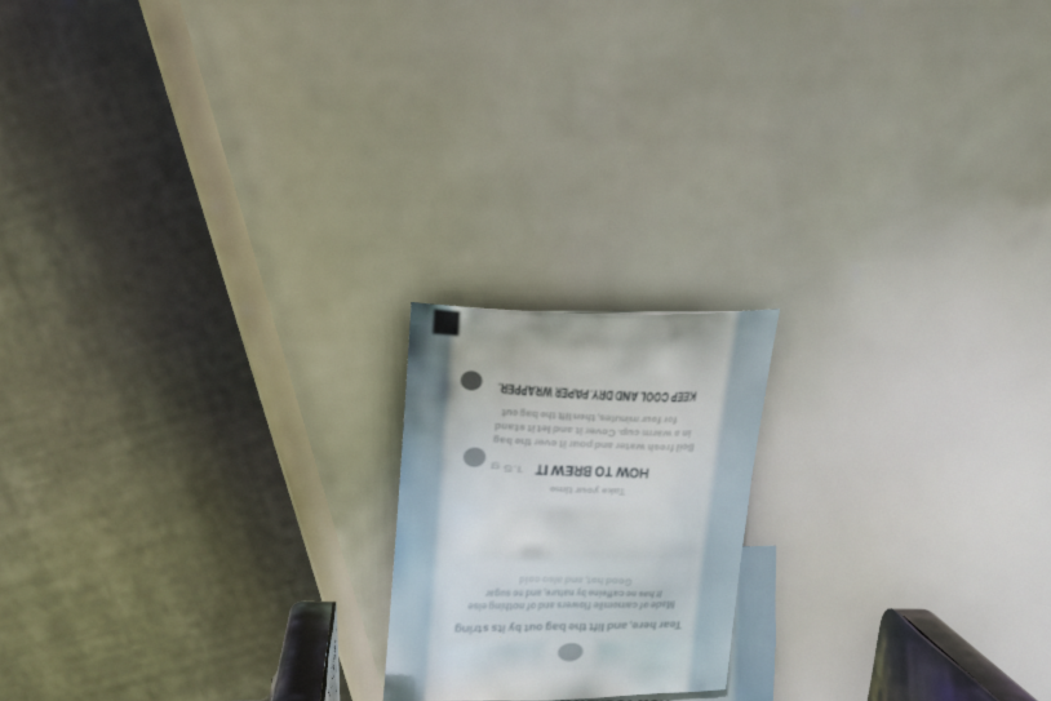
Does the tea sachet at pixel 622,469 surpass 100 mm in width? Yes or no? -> no
